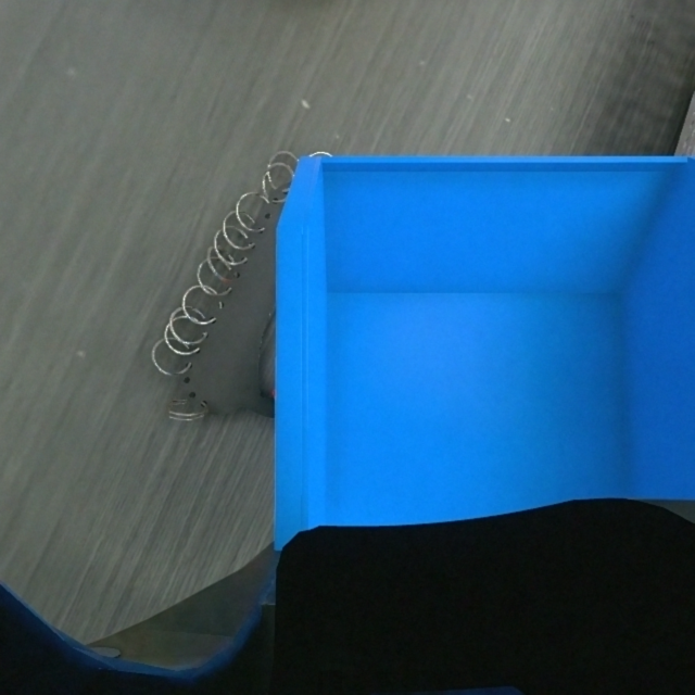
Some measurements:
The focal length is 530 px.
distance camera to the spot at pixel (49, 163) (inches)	12.8
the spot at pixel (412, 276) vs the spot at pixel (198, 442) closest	spot at pixel (412, 276)
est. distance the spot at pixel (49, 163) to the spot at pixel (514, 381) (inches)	12.0
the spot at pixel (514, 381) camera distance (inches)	7.0
